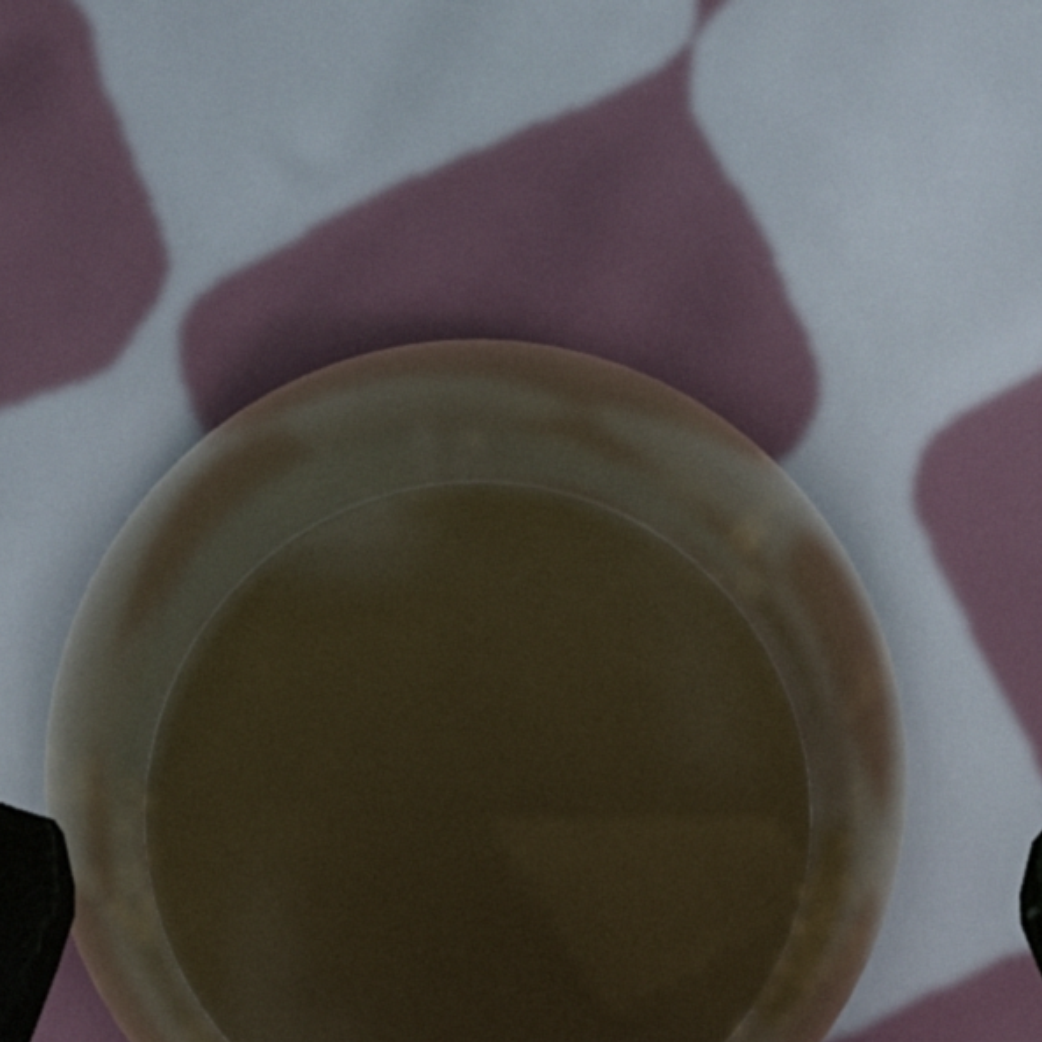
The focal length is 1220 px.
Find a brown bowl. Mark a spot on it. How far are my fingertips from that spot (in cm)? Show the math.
Where the fingertips would meet: pixel (538, 799), depth ≈ 10.7 cm
Brown bowl: pixel (572, 669), depth ≈ 12.1 cm
Forward = object depth − fingertip depth = 12.1 − 10.7 = 1.4 cm
Right of the fingertips ≈ 0.4 cm
Down from the fingertips ≈ -1.0 cm
Straight-line distance = √(forward² + right² + down²) = √(1.4² + 0.4² + (-1.0)²) = 1.8 cm
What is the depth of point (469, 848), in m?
0.120
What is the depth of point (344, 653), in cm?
12.1
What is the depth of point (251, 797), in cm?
12.0
